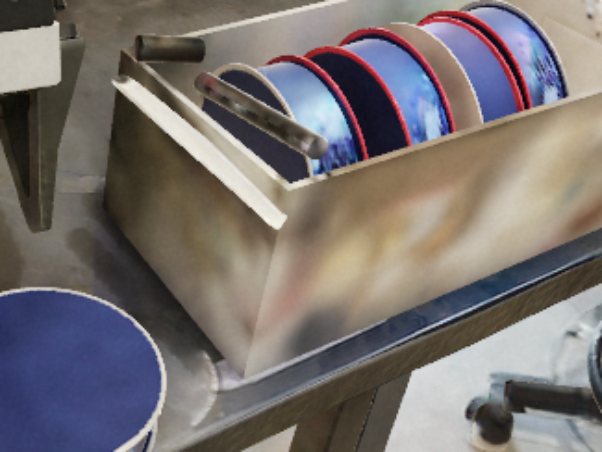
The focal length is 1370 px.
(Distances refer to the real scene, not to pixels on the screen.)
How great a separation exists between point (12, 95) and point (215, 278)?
118 millimetres

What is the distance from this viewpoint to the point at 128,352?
0.563 m

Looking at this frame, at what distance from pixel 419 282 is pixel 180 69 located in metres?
0.149

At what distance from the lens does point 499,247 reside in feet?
2.189

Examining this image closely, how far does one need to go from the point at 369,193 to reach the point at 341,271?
0.044m

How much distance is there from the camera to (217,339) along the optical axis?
0.609 m

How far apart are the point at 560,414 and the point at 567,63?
1.055 metres

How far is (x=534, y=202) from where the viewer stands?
659mm

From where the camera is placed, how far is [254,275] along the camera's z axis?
566 mm

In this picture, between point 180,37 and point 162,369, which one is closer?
point 162,369

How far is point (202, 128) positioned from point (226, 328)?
0.302 feet

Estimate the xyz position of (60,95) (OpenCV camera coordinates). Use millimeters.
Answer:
(-96, -52, 545)

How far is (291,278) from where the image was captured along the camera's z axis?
57.0 cm

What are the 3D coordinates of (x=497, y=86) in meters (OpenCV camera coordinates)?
(0.092, -0.066, 0.646)

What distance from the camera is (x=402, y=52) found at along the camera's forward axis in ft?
2.091

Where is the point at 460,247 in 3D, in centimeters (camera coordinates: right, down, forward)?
(7.5, 1.0, 64.3)

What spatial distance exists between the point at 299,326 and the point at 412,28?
157 millimetres

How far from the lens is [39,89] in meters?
0.539

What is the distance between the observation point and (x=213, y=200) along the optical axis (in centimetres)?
57.5
